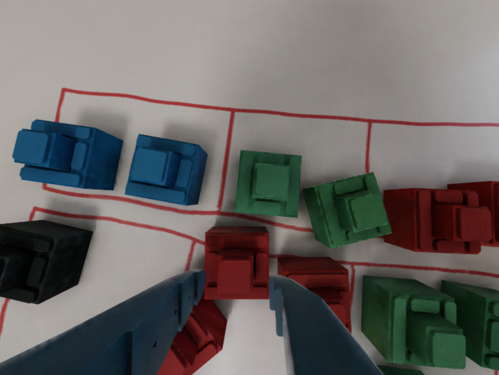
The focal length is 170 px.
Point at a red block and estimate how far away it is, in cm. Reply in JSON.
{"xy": [239, 250], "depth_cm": 8.1}
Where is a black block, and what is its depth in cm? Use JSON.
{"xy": [42, 256], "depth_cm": 8.1}
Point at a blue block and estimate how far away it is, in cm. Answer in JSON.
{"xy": [179, 164], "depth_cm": 8.6}
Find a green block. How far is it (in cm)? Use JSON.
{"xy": [423, 325], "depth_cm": 7.3}
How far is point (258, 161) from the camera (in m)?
0.084
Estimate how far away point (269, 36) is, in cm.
11.2
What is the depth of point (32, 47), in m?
0.111
